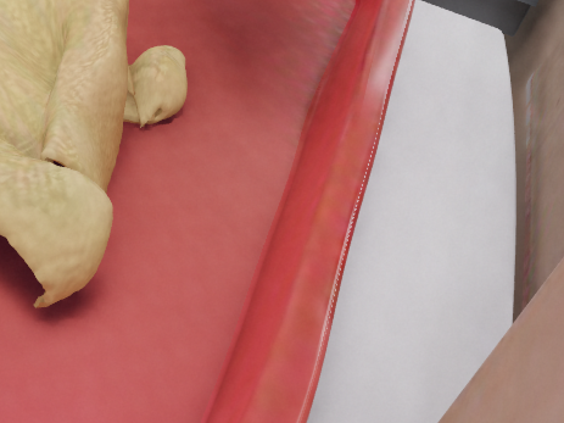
I'm wondering how far the point at <215, 32> is from the yellow cloth at pixel <37, 44>.
Answer: 3 in
What distance is the yellow cloth at pixel <37, 44> from the camera at?
Answer: 8 in
Which lies at the greater depth: the point at <464, 284> or the point at <39, 199>?
Answer: The point at <464, 284>
